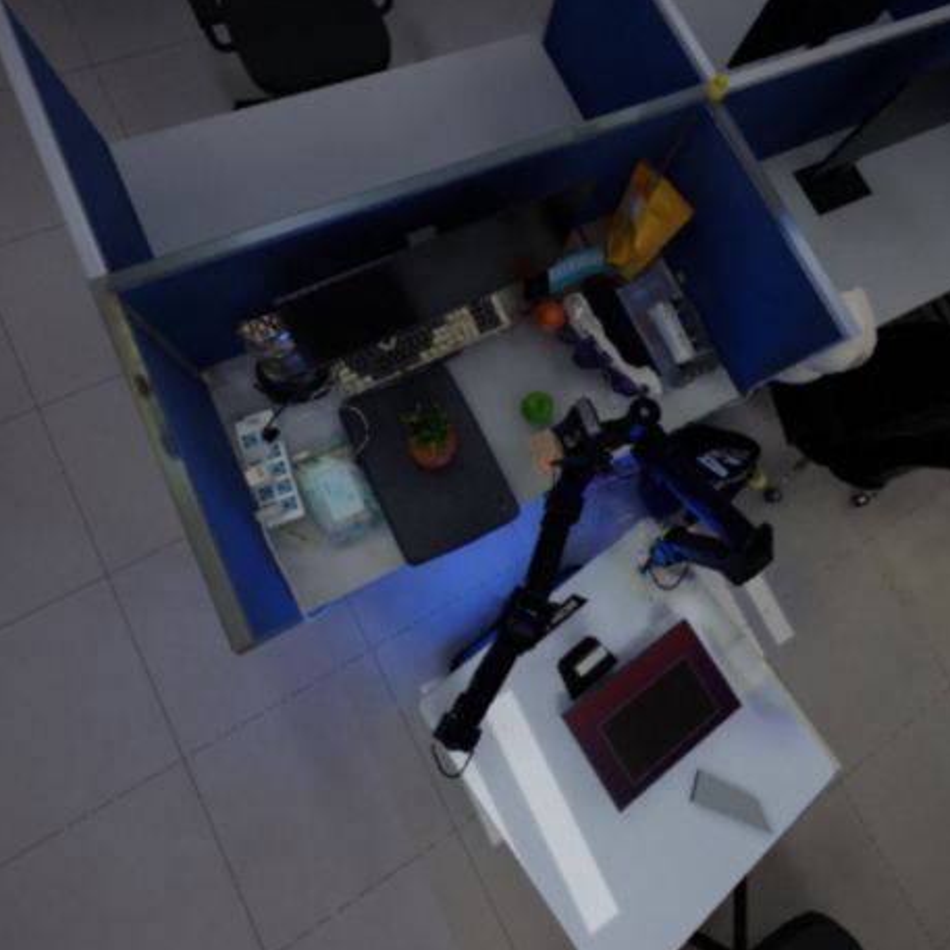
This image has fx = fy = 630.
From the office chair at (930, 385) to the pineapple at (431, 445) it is one hundred seventy-six centimetres.
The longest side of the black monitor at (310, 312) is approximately sixty-one centimetres.
